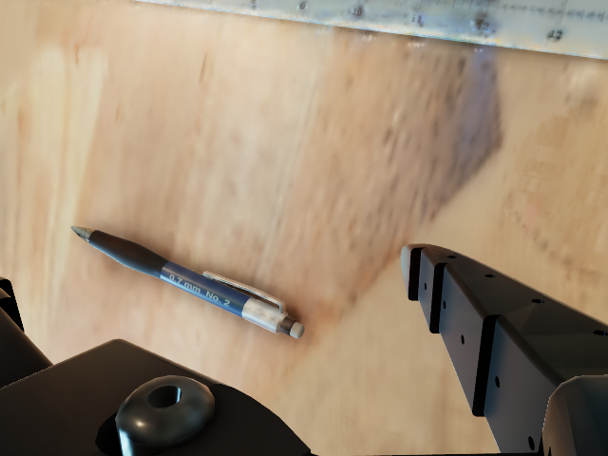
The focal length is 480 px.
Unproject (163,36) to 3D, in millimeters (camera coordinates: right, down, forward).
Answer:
(-70, -96, 241)

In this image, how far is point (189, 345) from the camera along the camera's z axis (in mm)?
234

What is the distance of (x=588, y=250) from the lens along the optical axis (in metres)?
0.17

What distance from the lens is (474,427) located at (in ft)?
0.60

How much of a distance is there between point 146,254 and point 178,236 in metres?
0.02

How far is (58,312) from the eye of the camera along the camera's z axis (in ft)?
0.88

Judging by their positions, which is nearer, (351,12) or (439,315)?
(439,315)

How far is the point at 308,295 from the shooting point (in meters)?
0.21

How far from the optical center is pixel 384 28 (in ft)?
0.64

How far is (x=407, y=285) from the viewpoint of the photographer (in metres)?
0.10

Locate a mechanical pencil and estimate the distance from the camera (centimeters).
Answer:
[230,297], 21.3 centimeters

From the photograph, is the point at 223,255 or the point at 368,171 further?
the point at 223,255

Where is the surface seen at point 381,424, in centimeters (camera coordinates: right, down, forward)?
(3.2, 8.0, 19.7)

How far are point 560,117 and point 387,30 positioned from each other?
0.242ft

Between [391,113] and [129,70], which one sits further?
[129,70]

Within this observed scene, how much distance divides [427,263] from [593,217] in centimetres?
11.1

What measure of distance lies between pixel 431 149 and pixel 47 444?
181 millimetres

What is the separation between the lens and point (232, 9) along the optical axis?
0.727 feet
